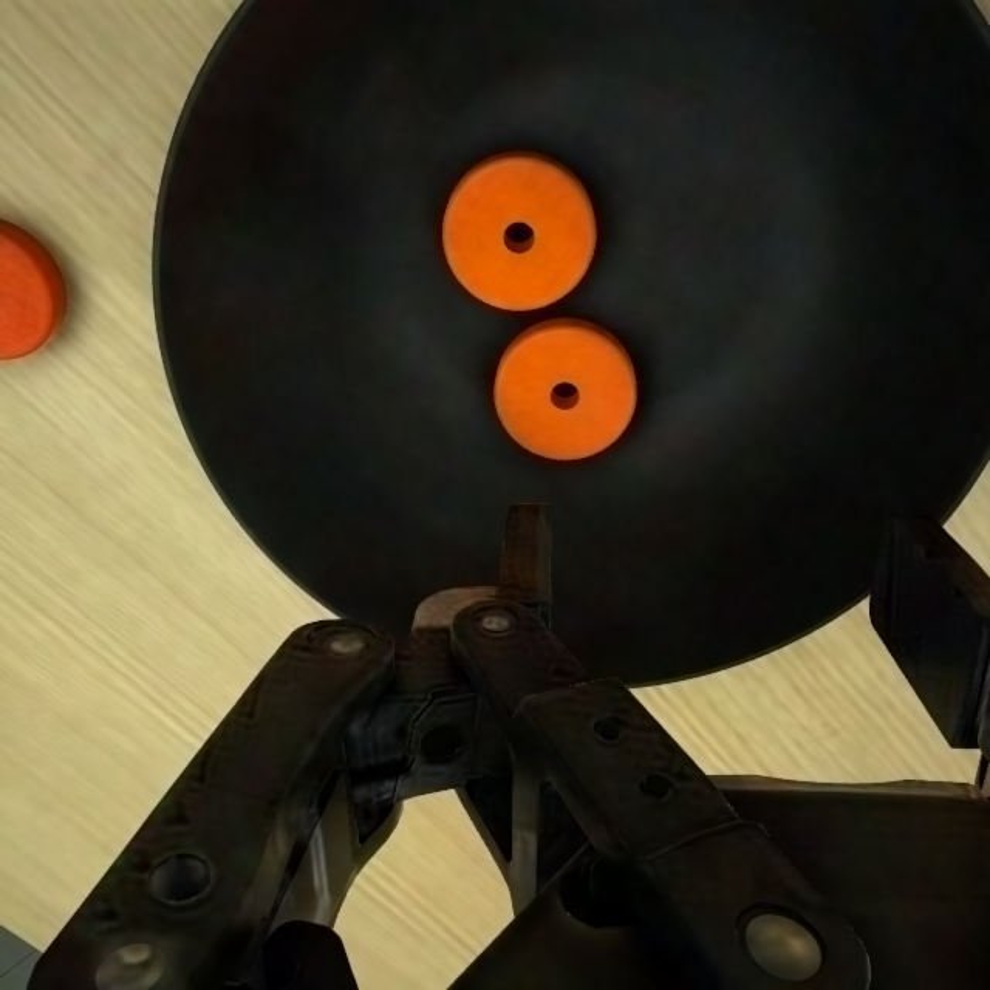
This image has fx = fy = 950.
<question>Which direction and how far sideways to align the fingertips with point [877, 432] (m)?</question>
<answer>right: 0.05 meters</answer>
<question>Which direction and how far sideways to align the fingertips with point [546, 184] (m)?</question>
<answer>left: 0.03 meters</answer>
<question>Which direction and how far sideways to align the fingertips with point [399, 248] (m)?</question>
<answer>left: 0.06 meters</answer>
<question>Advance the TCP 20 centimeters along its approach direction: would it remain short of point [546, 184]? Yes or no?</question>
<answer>no</answer>
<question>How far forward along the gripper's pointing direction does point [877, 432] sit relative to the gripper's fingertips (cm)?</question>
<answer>6 centimeters</answer>
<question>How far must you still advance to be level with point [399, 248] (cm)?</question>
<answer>9 centimeters</answer>
